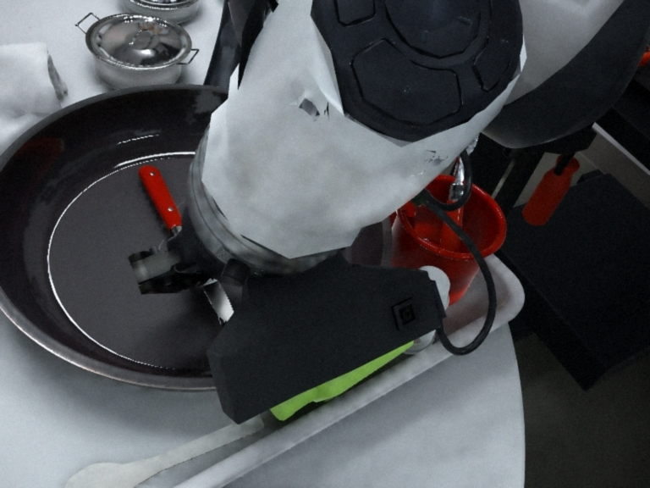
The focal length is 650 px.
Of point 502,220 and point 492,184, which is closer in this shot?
point 502,220

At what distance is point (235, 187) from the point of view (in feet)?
0.894

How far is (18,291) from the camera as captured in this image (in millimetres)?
469

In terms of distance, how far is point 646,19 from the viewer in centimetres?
27.2

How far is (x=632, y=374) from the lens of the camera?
58.70 inches

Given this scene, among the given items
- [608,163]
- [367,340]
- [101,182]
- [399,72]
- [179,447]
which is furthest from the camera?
[608,163]

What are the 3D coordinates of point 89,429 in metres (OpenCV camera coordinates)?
(-0.158, 0.124, 0.435)

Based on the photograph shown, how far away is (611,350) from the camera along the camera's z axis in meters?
1.238

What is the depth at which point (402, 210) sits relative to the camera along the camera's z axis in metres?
0.512

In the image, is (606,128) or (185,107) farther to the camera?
(185,107)

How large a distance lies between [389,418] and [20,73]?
1.390 ft

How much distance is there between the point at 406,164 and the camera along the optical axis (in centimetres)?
20.7

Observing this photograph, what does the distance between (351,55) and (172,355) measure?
34.4cm

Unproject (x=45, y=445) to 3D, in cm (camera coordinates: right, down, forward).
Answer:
(-18.2, 13.1, 42.3)

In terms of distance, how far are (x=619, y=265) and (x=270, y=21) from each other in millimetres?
1349

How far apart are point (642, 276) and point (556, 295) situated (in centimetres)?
23.1

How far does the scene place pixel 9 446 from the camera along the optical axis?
419 millimetres

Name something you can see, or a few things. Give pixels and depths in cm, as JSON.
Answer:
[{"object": "stainless steel lid", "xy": [164, 41], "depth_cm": 66.9}, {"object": "spoon", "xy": [114, 475], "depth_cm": 41.7}, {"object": "knife", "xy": [147, 174], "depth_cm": 57.1}, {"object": "small steel pot", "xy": [107, 75], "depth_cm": 65.4}]
